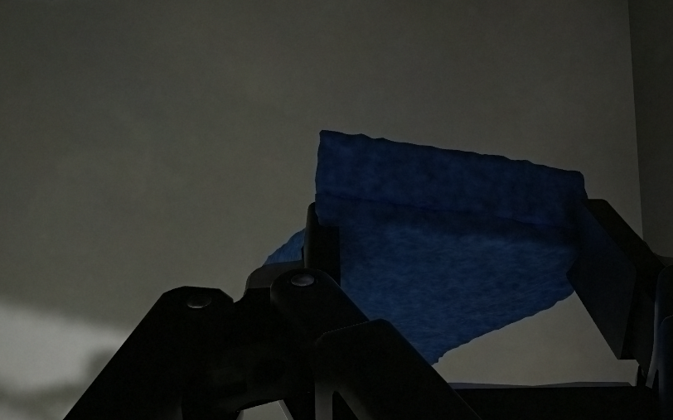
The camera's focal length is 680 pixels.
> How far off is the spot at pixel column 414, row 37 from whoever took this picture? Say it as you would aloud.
five hundred sixty-four millimetres
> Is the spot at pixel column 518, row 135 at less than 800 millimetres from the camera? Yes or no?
yes
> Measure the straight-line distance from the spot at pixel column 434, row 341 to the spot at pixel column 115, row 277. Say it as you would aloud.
two hundred sixty-one millimetres
